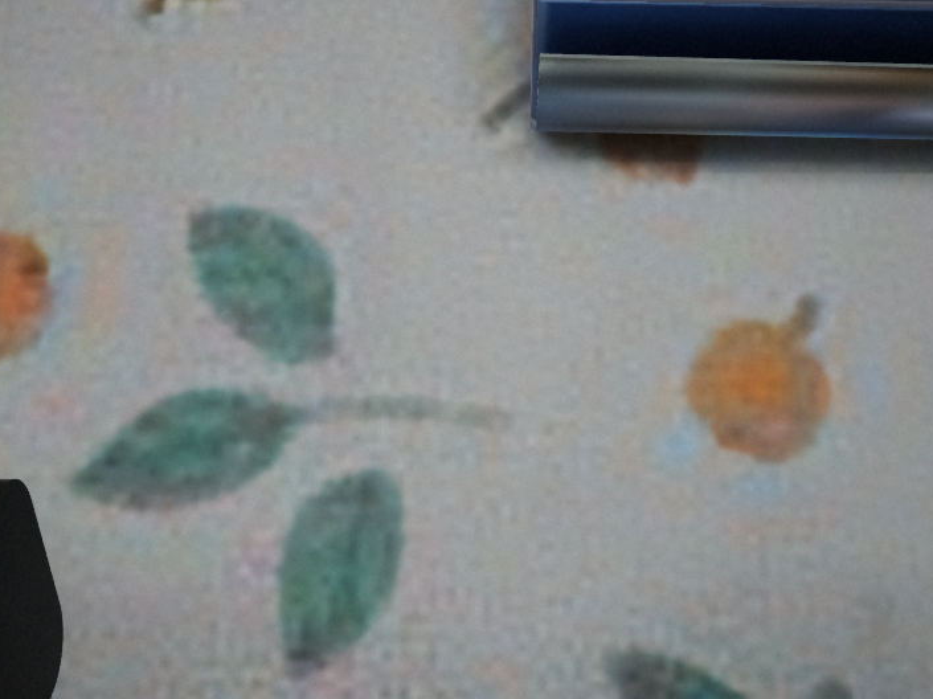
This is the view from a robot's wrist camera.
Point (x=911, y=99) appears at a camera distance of 201 millimetres.
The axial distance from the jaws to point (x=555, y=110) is 116 millimetres.
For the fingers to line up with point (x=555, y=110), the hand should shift 7 millimetres right.
